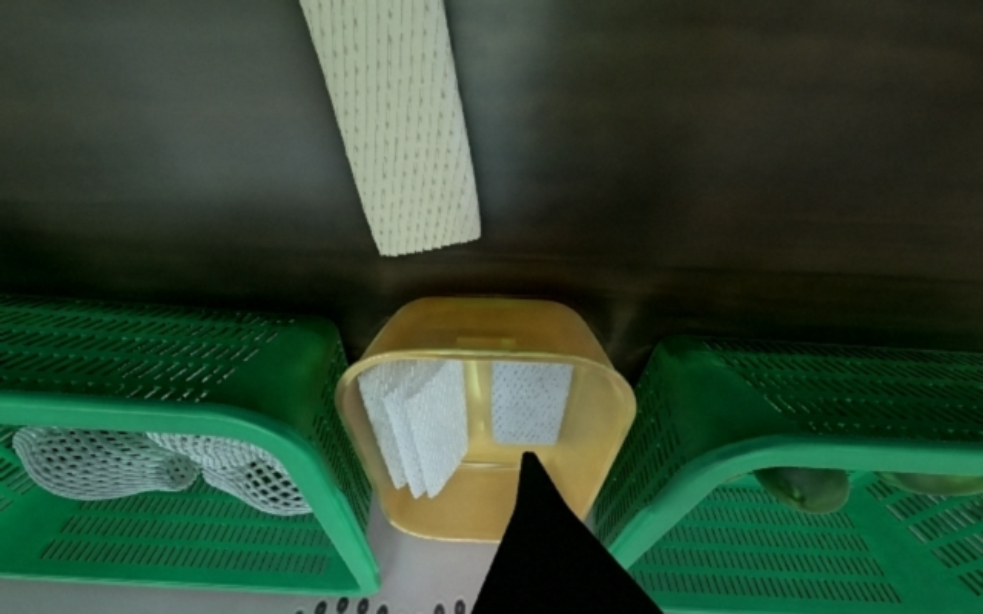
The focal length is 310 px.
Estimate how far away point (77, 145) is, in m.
0.157
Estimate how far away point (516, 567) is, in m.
0.071
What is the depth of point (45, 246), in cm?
19.2
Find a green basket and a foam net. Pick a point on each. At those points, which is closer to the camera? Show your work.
Green basket: pixel (48, 341), depth ≈ 16.6 cm
Foam net: pixel (374, 92), depth ≈ 13.2 cm
Compare the depths: 13.2 < 16.6
Closer to the camera: foam net
